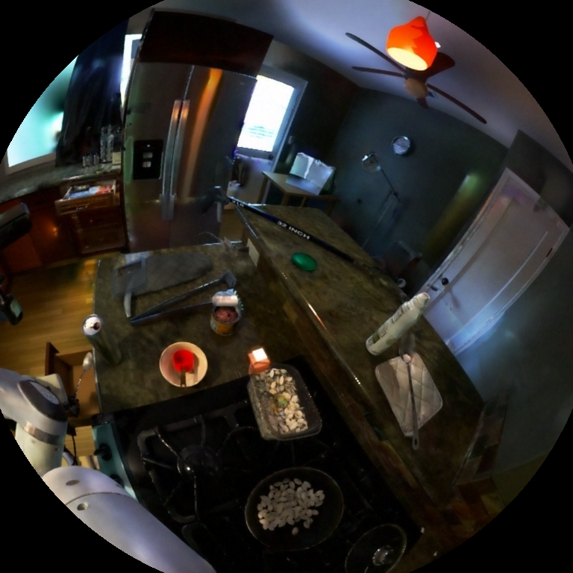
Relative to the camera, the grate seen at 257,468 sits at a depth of 32.9 centimetres.
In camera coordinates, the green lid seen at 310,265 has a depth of 66.6 centimetres.
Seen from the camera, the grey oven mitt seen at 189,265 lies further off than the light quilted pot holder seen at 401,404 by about 28.8 centimetres.
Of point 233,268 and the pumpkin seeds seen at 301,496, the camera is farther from point 233,268.
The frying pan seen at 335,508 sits 26.6 centimetres from the camera.
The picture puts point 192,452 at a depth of 33.0 centimetres.
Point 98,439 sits 27.5 centimetres from the camera.
